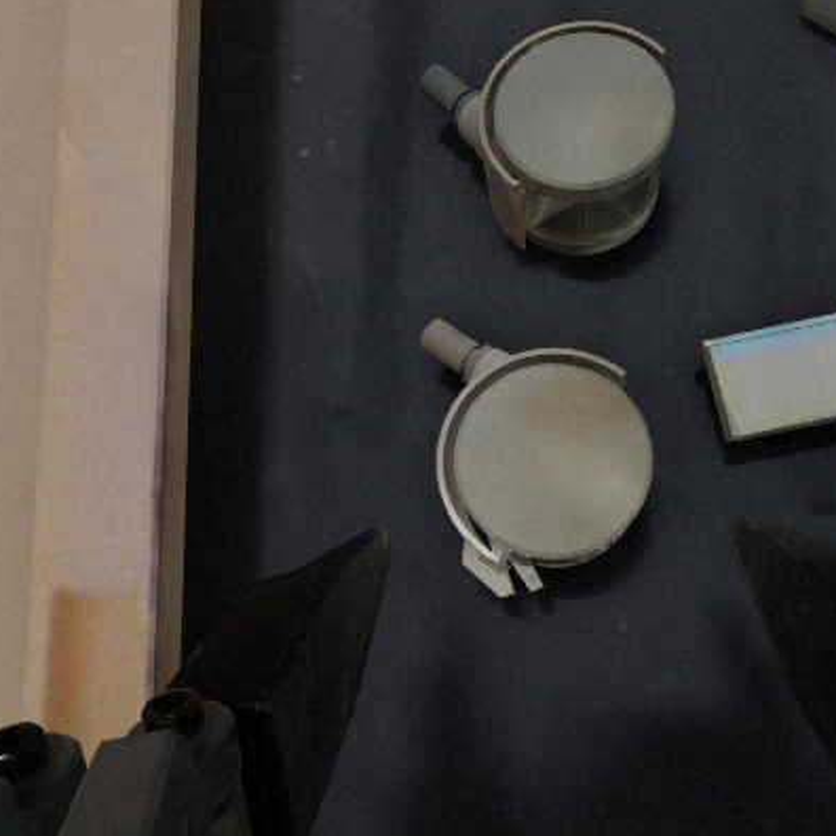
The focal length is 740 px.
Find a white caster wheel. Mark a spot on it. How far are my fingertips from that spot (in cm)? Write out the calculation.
Where the fingertips would meet: pixel (557, 530), depth ≈ 13.4 cm
White caster wheel: pixel (539, 469), depth ≈ 15.4 cm
Ahead = object depth − fingertip depth = 15.4 − 13.4 = 2.0 cm
Right of the fingertips ≈ -0.2 cm
Down from the fingertips ≈ -1.0 cm
Total distance = √(ahead² + right² + down²) = √(2.0² + (-0.2)² + (-1.0)²) = 2.2 cm
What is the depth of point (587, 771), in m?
0.18
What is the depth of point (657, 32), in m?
0.22
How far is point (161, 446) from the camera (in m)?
0.15
